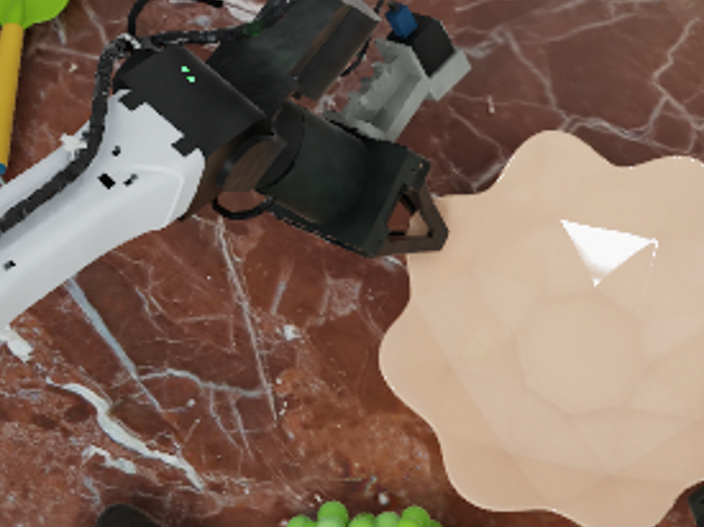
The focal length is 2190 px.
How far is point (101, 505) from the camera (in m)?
1.401
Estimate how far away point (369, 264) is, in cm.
143.2
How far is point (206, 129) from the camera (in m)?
1.150
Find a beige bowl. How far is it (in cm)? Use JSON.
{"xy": [602, 349], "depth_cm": 138.5}
